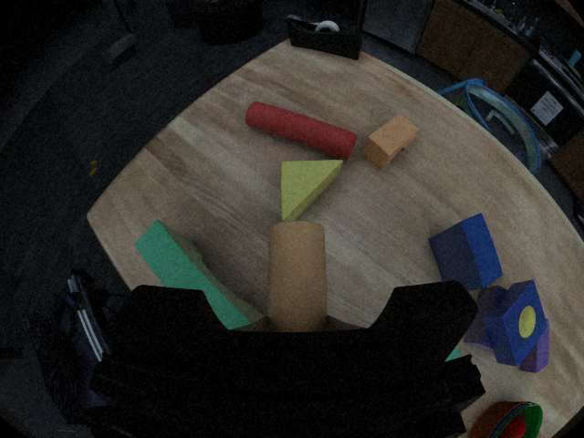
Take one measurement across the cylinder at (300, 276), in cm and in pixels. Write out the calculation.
True size ≈ 3.6 cm
Edges: (268, 276), (325, 276)
Apparent size = 325 − 268 = 57 px
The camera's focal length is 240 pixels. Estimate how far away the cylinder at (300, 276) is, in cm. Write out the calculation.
Distance from the camera = focal length × true size / apparent size = 240 × 3.6 / 57 = 15.2 cm
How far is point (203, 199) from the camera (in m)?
0.31
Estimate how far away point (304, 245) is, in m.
0.14
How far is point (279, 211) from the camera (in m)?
0.30
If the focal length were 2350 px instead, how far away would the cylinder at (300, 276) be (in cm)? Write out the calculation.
Distance from the camera = focal length × true size / apparent size = 2350 × 3.6 / 57 = 148.4 cm
